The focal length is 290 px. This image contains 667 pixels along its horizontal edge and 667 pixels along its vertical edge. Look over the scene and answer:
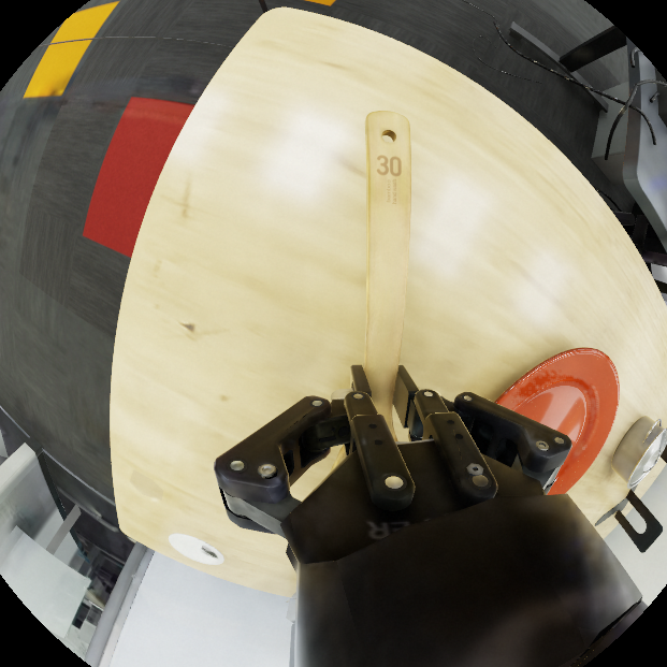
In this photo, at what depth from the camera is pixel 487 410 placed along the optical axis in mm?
108

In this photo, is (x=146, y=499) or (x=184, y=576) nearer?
(x=146, y=499)

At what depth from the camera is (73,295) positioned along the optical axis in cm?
90.4

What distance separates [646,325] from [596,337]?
12.9cm

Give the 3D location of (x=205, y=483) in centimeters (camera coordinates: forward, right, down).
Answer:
(26.5, -14.2, 16.7)

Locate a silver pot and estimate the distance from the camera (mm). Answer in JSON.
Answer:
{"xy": [623, 458], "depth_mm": 253}

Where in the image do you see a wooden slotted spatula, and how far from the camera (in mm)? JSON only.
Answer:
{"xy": [381, 205], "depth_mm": 131}

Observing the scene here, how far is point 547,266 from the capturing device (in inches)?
7.79

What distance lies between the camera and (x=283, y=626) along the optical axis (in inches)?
16.24

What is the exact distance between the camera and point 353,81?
6.13 inches

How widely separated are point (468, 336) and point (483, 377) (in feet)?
0.146

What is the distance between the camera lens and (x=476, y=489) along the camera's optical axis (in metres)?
0.062

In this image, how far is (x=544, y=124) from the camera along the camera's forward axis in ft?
2.257

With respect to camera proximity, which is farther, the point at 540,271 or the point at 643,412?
the point at 643,412

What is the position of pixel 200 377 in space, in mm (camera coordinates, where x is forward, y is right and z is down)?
(225, -114, 38)

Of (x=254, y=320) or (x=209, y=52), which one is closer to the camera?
(x=254, y=320)

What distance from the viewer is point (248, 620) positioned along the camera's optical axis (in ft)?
1.308

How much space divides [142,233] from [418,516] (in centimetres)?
25.4

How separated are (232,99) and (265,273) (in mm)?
146
